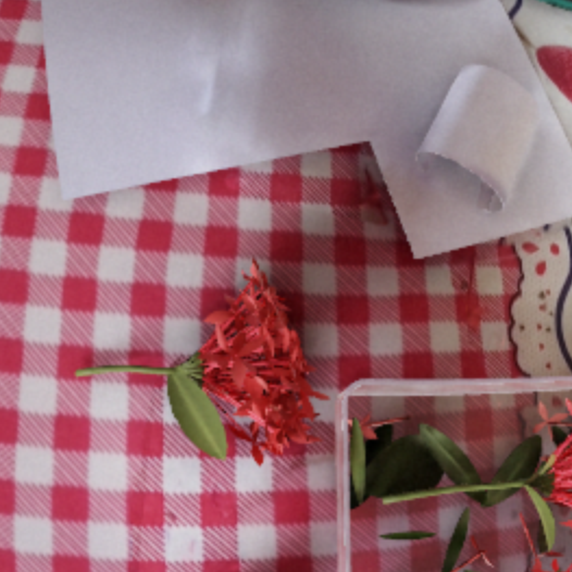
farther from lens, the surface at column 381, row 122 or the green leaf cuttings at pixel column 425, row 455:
the surface at column 381, row 122
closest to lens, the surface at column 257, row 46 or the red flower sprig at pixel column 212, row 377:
the red flower sprig at pixel column 212, row 377
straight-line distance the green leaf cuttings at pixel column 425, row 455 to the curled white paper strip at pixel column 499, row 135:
11.9 centimeters
